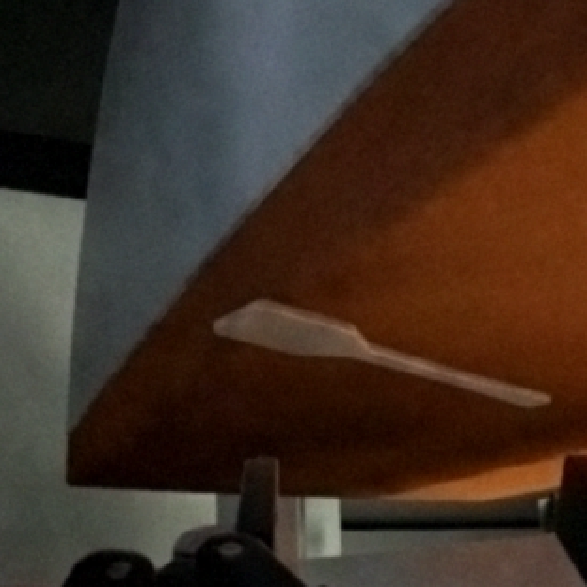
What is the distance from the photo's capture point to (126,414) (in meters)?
0.318

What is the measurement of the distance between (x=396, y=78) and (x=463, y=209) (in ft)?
0.106

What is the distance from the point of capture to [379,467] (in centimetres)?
42.4

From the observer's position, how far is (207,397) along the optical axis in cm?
25.9

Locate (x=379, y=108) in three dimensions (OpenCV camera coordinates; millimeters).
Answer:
(17, -39, 147)

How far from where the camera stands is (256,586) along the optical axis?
0.102 m

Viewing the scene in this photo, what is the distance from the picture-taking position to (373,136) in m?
0.147

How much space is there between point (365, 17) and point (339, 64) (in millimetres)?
14

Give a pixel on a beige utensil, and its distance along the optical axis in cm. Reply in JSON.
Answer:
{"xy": [249, 322], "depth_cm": 17.8}

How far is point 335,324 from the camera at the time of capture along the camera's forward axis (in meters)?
0.184

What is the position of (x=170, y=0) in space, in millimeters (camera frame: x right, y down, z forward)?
(-73, -175, 399)

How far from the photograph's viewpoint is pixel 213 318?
222mm

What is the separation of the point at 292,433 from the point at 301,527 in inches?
28.10

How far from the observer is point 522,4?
0.356 ft
